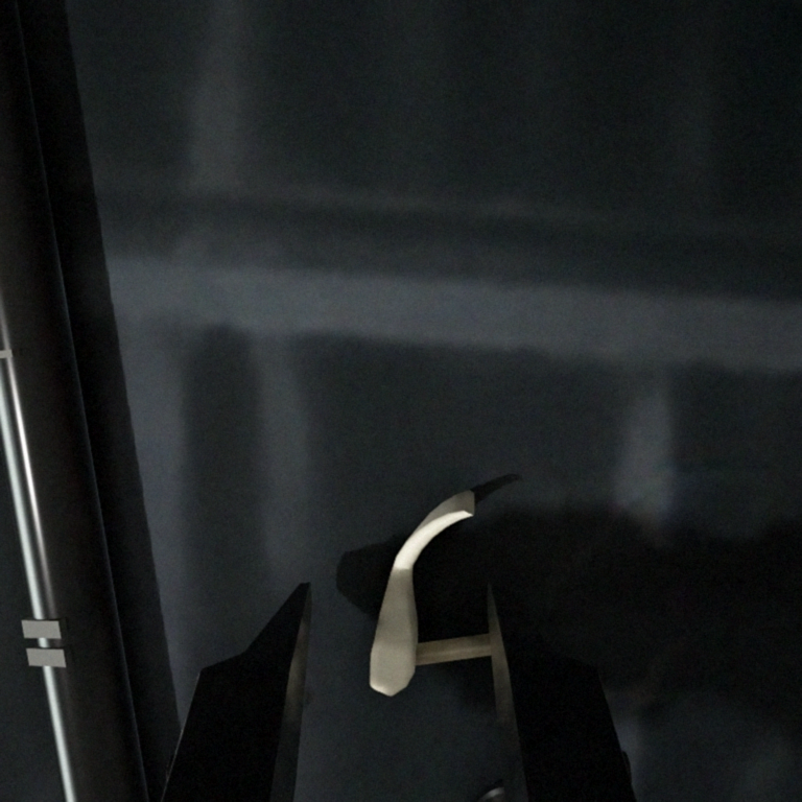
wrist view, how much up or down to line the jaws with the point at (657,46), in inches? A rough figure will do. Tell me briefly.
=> Nudge it 4 inches up.
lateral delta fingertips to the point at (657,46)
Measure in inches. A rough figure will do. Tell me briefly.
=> Best guess: 2 inches right.
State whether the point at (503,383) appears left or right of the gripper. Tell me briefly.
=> Right, I think.
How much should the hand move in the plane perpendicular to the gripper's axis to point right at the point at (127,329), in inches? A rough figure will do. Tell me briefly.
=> Go 2 inches left and 2 inches up.
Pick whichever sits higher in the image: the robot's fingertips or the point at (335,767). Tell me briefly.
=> In the image, the robot's fingertips appear higher than the point at (335,767).
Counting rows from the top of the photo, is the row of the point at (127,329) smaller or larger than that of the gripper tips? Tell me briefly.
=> The row number is smaller for the point at (127,329).
